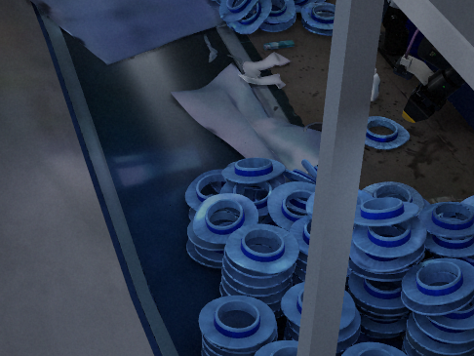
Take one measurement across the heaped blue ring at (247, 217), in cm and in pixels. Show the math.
True size ≈ 13.2 cm
Edges: (196, 234), (250, 199)
Size in pixels = √((250 − 196)² + (234 − 199)²) = 64 px
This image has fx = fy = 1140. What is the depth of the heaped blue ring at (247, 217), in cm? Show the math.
Distance = focal length × true size ÷ size in pixels = 1140 × 13.2 ÷ 64 = 235.1 cm
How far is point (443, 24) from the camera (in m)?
1.20
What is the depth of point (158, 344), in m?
2.06
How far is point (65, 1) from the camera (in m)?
3.08
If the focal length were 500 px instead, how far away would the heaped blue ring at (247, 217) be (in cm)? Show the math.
Distance = focal length × true size ÷ size in pixels = 500 × 13.2 ÷ 64 = 103.1 cm
